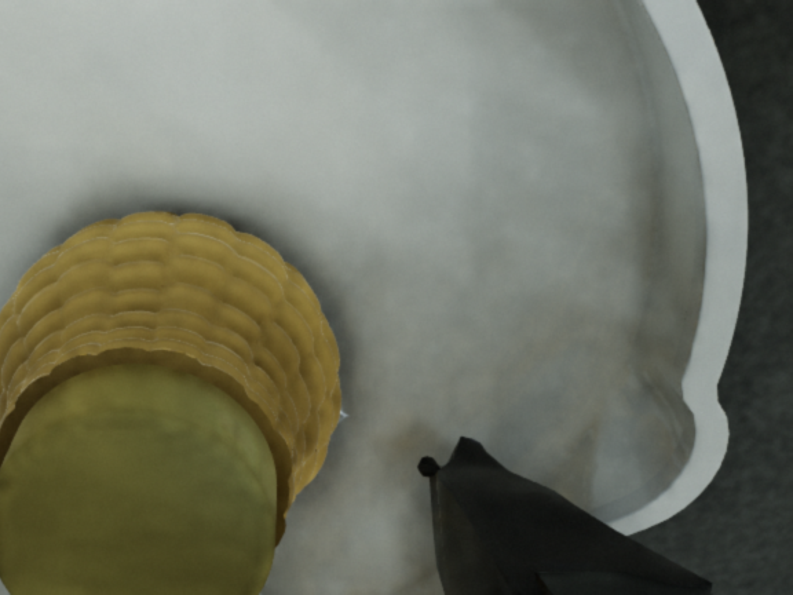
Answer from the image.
**Could you work out how far sideways the hand needs to shift to line up with the spot at (x=340, y=32)? Report lengths in mm.**
17 right

**What lateral offset separates the spot at (x=83, y=230) from the gripper's fingertips? Report lengths in mm.**
10 left

**From the wrist cam's point of view, where is the spot at (x=181, y=255) relative to the gripper's aim, horizontally and vertically? Report lengths in mm.**
1 right, 18 up

